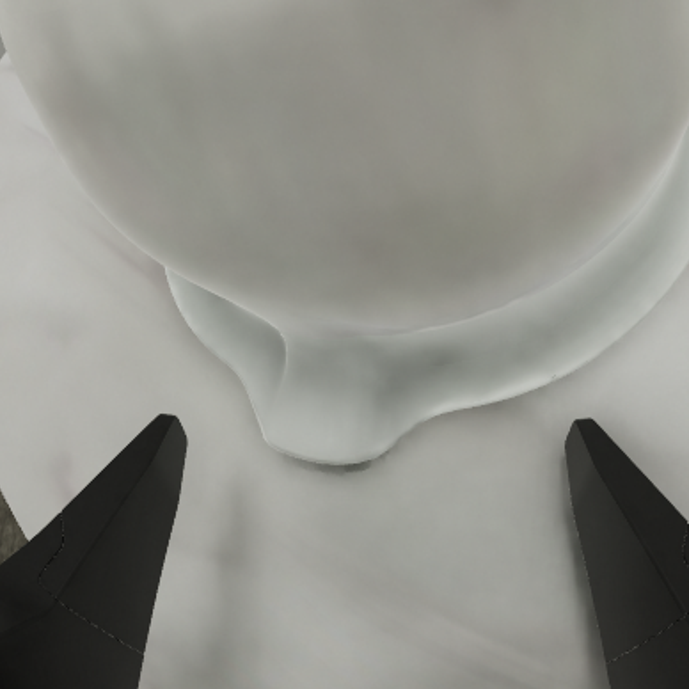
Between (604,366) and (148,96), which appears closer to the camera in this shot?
(148,96)

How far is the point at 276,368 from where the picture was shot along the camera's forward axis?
143 mm

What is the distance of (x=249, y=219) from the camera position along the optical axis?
0.212 ft

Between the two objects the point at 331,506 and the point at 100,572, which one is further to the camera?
the point at 331,506

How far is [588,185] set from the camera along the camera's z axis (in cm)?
6.3

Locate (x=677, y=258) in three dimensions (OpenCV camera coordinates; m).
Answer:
(0.084, -0.018, 0.107)

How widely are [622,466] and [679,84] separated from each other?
0.230 feet

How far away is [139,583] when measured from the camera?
0.093m

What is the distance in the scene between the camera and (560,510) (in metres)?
0.113

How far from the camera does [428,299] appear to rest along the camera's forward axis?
8.4cm

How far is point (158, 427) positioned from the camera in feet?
0.345

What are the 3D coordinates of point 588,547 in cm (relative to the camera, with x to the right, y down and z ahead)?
(4.9, 4.6, 9.3)

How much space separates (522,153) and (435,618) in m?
0.117

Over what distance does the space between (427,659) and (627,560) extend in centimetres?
6.8

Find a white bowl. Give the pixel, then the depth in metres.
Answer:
(412, 166), 0.055 metres

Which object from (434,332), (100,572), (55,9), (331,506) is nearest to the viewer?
(55,9)

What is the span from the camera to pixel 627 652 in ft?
0.249

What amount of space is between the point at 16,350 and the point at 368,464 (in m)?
0.166
